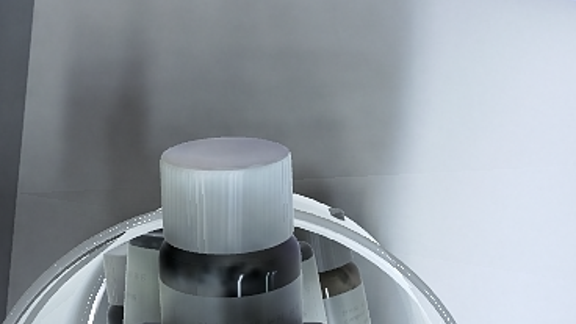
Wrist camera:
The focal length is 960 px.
Between the surface at 504,21 and the surface at 183,252, the one that lies farther from the camera is the surface at 504,21.
From the lens, the surface at 302,194 is about 0.273 metres away.
In terms of distance to the camera, between the surface at 323,58 and the surface at 254,172 the larger belongs to the surface at 323,58.
The 3D distance between the surface at 504,21 and the surface at 183,252 comes to 0.150 metres.
Behind the surface at 265,187, at a greater camera distance, sits the surface at 435,30, by 0.122 metres.
The surface at 254,172 and the surface at 265,187 sit about 0.003 metres from each other.
Between the surface at 302,194 and the surface at 323,58, the distance is 0.039 metres.
